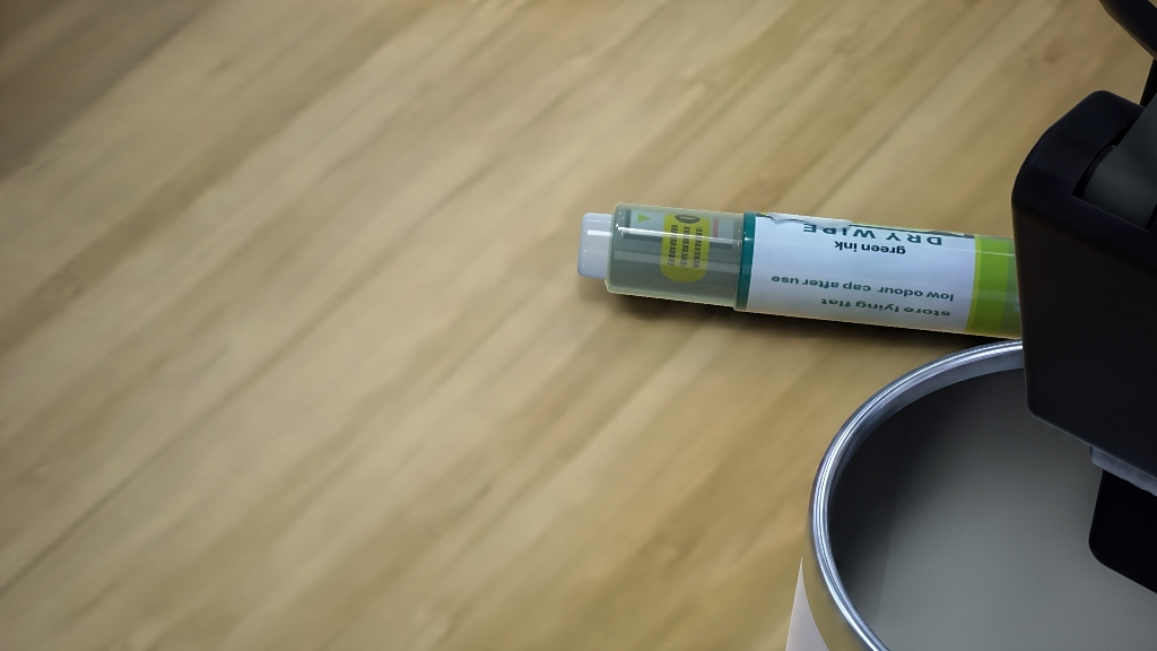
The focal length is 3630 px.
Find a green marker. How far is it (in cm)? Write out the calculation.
Pixel: (678, 267)
Opposite edges: (797, 316), (807, 216)
Size in the image = sqrt((807 - 797)**2 + (316 - 216)**2) = 100 px
Actual size ~ 2.0 cm
Distance from the camera = focal length * actual size / size in the image = 3630 * 2.0 / 100 = 72.6 cm
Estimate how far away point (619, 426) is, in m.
0.685
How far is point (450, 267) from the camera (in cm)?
71.5
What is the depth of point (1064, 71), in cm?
78.0
